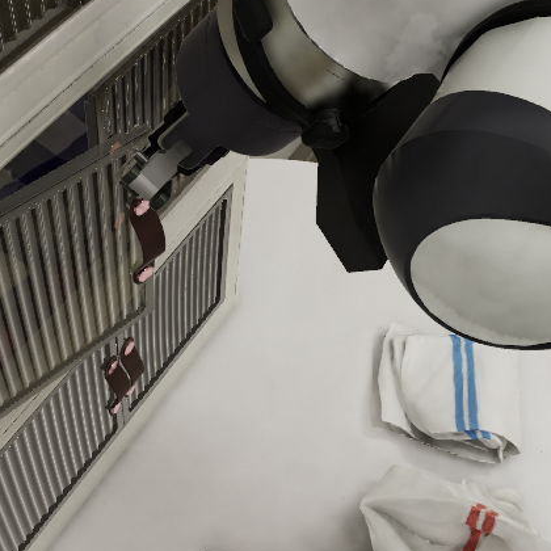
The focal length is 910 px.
### Does the white stacked cabinet @ (62, 429) fall at a range of less than 100cm from the camera? Yes or no?
yes

### Does the spot at (148, 415) fall at a range of less than 70cm from the camera? Yes or no?
no

### Does the spot at (425, 37) fall at a range of less than 90cm from the camera? Yes or no?
yes

### Does the spot at (310, 308) fall at a range of less than 200cm from the camera? Yes or no?
yes

### Does the spot at (474, 188) fall at a range of less than 40cm from the camera? Yes or no?
yes

### Does the spot at (80, 543) fall at a range of less than 150cm from the camera? Yes or no?
yes

### What's the distance from my viewpoint to the spot at (358, 385) in centimeters?
Seen from the camera, the spot at (358, 385) lies at a depth of 107.0cm.

### the camera and the spot at (346, 469) less than 50cm apart? Yes or no?
no

